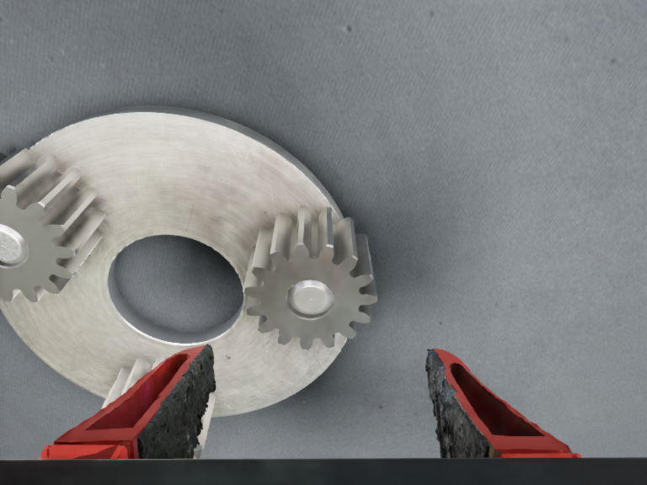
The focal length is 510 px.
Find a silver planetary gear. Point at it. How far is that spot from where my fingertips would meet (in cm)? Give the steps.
Where the fingertips would meet: at (319, 349), depth: about 15.0 cm
Silver planetary gear: at (50, 234), depth: about 14.8 cm
Ahead = object depth - fingertip depth = 14.8 - 15.0 = -0.2 cm
Right of the fingertips: about -7.8 cm
Down from the fingertips: about -3.4 cm
Total distance = sqrt(ahead^2 + right^2 + down^2) = sqrt((-0.2)^2 + (-7.8)^2 + (-3.4)^2) = 8.5 cm
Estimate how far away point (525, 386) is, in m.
0.227
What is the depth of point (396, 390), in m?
0.228
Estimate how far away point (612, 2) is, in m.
0.147
